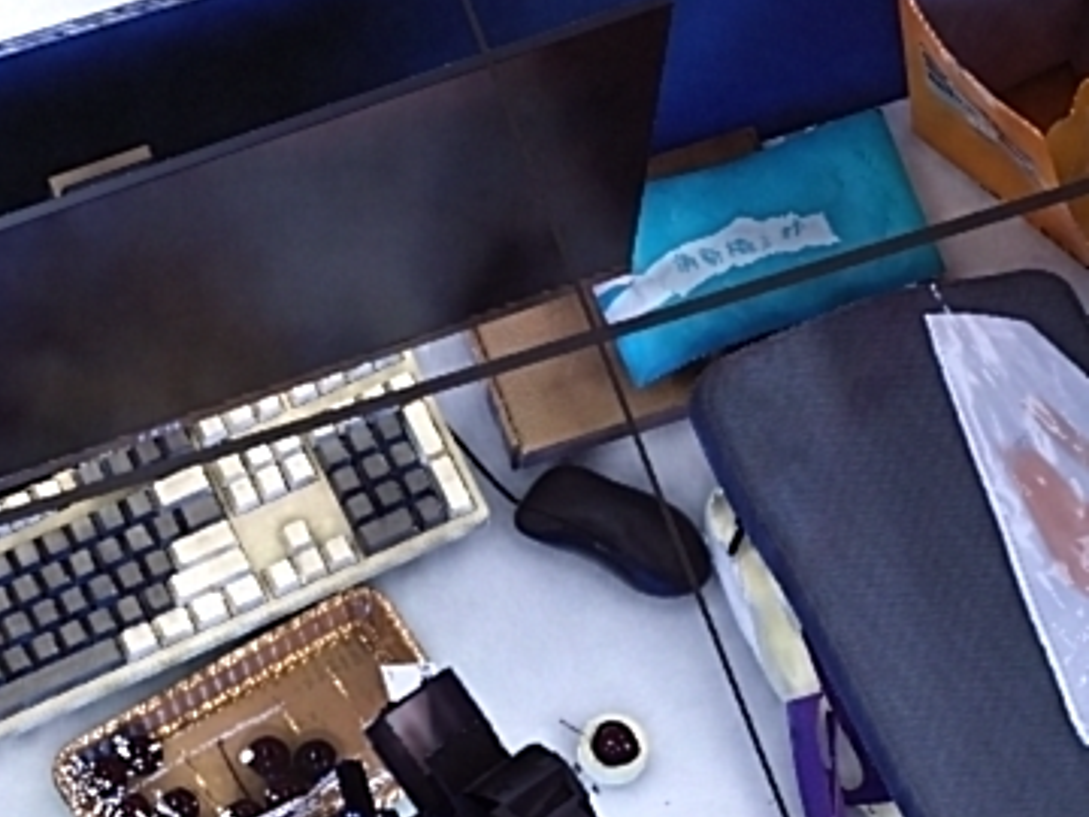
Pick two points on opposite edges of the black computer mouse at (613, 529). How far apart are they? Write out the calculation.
Actual span ≈ 5.5 cm
Endpoints: (596, 567), (634, 487)
Span in the image = √((634 - 596)² + (567 - 487)²) = 89 px
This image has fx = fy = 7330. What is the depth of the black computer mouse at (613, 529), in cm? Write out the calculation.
Distance from the camera = focal length × actual span / span in the image = 7330 × 5.5 / 89 = 453.0 cm
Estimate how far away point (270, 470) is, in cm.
451.2
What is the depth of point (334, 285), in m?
4.287
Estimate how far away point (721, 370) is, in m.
4.454
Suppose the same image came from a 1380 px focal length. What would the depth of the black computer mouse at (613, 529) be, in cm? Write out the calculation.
Distance from the camera = focal length × actual span / span in the image = 1380 × 5.5 / 89 = 85.3 cm
